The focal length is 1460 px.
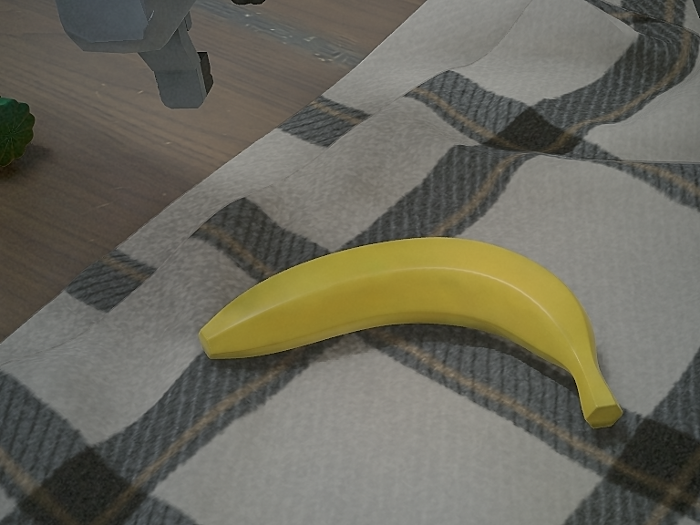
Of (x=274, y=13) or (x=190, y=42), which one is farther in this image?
(x=274, y=13)

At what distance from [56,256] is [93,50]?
7.28 inches

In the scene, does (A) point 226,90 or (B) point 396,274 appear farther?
(A) point 226,90

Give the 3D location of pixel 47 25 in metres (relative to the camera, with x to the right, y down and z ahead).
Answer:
(-0.176, -0.138, 0.851)

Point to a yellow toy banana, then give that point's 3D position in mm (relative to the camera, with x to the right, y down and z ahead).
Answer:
[343,279], at (-3, 7, 607)

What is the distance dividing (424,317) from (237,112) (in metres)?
0.212

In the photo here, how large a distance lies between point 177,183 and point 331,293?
0.511 ft

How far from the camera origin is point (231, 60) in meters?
0.821

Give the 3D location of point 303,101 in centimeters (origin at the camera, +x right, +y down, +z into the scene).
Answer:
(-2.5, -8.7, 78.8)

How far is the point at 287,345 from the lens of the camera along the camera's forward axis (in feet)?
1.997

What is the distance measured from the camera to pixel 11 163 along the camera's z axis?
74.2 centimetres

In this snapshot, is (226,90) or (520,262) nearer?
(520,262)

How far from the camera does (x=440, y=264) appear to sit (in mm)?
611

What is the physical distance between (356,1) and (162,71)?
32.4cm

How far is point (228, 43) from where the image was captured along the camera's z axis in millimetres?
836

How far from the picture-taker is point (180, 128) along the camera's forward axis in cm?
76.7

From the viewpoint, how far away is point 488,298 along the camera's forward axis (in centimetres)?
60.7

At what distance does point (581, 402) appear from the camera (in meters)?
0.577
